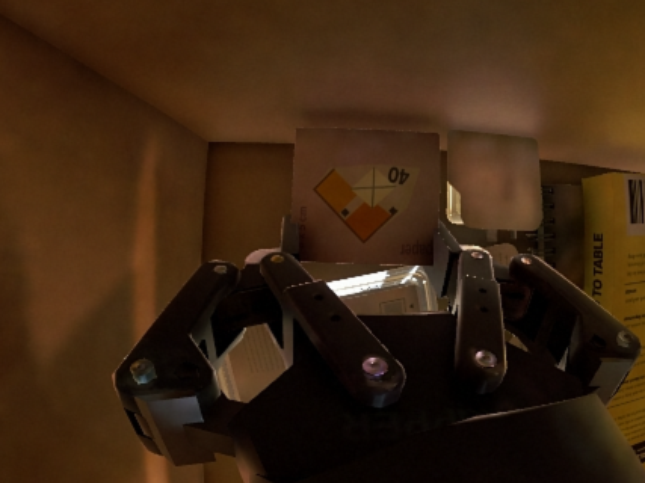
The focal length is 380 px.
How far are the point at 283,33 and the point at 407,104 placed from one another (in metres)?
0.065

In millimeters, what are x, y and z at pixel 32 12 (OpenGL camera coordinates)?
(-71, 56, -60)

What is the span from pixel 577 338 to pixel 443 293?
0.060 m

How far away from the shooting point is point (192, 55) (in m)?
0.097

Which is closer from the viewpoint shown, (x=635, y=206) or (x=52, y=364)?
(x=52, y=364)

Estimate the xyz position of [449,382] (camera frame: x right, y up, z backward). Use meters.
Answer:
(0.028, -0.031, -0.076)

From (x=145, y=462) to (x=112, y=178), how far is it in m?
0.131

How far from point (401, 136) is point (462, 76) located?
0.153 ft

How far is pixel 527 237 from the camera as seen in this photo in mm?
200

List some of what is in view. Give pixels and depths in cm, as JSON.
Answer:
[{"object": "pale pink box", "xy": [339, 195], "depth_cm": 15.1}]

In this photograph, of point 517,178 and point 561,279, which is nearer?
point 561,279

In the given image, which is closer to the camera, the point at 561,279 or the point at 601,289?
the point at 561,279

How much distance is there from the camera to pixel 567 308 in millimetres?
99

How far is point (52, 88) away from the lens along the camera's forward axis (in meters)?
0.083

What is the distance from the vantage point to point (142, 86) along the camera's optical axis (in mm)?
120

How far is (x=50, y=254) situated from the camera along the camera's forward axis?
0.303 feet

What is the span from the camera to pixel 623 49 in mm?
69

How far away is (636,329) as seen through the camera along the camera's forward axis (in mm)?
158
